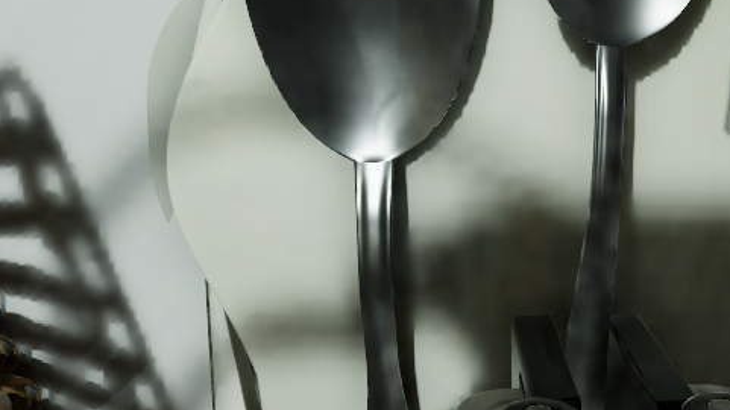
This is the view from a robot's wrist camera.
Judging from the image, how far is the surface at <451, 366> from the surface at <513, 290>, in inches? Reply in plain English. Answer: It's about 0.9 inches.
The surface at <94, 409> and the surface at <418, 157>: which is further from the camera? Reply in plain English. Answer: The surface at <94, 409> is further away.
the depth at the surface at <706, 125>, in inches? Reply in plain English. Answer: Roughly 6.3 inches.
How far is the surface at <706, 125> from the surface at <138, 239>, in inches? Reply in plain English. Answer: Just about 4.9 inches.
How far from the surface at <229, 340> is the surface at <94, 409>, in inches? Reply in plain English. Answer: Roughly 1.6 inches.
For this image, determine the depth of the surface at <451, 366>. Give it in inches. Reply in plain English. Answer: The depth is 7.4 inches.
